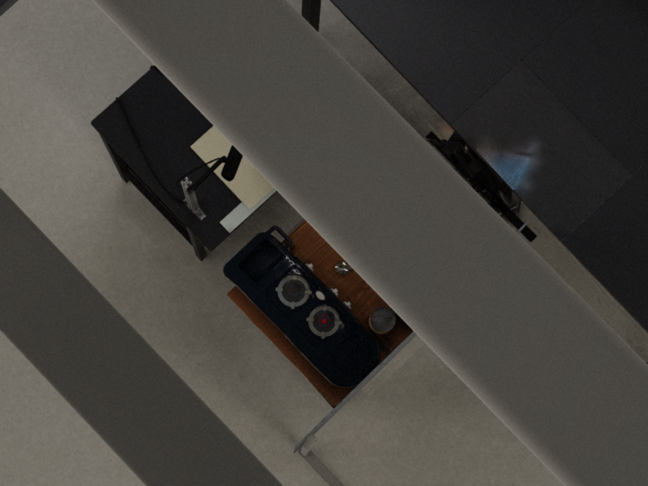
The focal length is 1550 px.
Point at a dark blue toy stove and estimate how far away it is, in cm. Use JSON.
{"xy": [265, 276], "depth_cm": 398.9}
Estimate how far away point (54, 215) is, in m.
4.74
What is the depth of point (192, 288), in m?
4.71
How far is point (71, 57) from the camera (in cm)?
481.6
